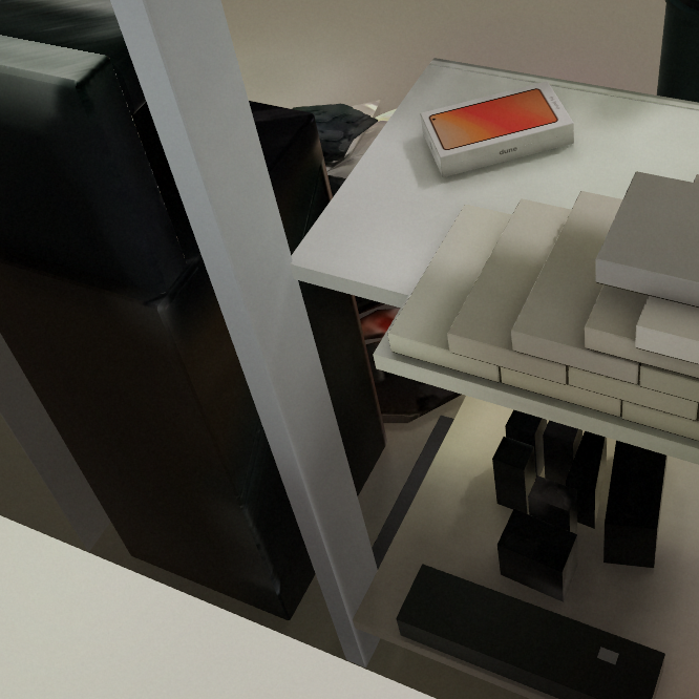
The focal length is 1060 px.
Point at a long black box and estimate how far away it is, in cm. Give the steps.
Position in the image: (493, 638)
Endpoints: (407, 594), (655, 693)
Size in pixels = √((655 − 407)² + (693 − 594)²) = 267 px
Real size ≈ 33.1 cm
Distance from the camera = focal length × real size / size in pixels = 1060 × 33.1 / 267 = 131.4 cm
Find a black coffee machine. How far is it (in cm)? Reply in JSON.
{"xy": [57, 135], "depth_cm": 99.7}
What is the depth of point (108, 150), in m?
0.984
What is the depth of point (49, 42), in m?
0.998
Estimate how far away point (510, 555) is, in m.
1.399
